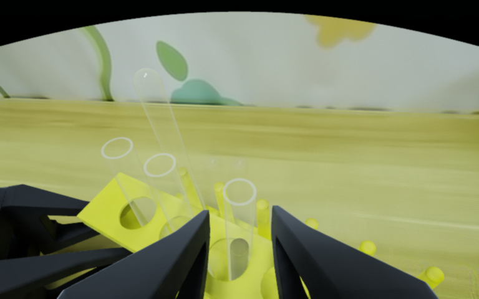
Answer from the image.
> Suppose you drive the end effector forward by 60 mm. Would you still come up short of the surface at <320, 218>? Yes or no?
Yes
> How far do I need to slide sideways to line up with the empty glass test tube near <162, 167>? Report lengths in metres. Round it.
Something like 0.04 m left.
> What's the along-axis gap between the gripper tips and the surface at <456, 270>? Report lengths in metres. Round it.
About 0.06 m, forward only.
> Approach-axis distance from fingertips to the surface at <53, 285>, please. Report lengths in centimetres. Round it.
That'd be 7 cm.
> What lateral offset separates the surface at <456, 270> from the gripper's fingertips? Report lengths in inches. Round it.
Should be 7 in right.
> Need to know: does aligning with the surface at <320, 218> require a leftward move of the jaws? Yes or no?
No
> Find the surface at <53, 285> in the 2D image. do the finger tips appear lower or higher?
In the 2D image, the finger tips appear higher than the surface at <53, 285>.
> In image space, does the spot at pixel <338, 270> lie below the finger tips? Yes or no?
Yes.
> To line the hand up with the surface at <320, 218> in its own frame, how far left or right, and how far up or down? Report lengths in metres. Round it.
You'd move 0.07 m right and 0.08 m down.
